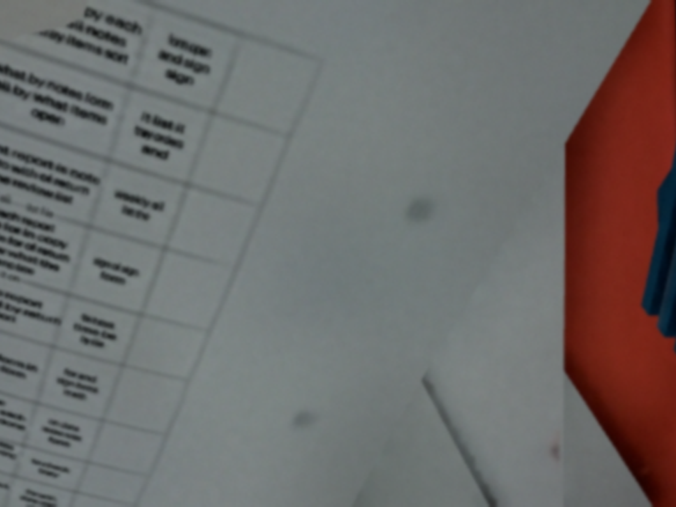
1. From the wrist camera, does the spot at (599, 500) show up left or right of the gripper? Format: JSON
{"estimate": "right"}
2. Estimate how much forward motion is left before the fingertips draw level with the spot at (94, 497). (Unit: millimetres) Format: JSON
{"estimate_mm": 89}
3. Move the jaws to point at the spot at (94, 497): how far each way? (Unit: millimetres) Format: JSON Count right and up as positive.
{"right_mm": -46, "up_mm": -116}
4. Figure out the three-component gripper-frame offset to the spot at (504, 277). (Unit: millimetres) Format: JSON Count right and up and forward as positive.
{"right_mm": 48, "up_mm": -55, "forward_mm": 85}
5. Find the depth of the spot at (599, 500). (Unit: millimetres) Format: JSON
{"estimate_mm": 237}
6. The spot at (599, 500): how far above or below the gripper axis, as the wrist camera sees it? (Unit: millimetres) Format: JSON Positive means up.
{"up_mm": -133}
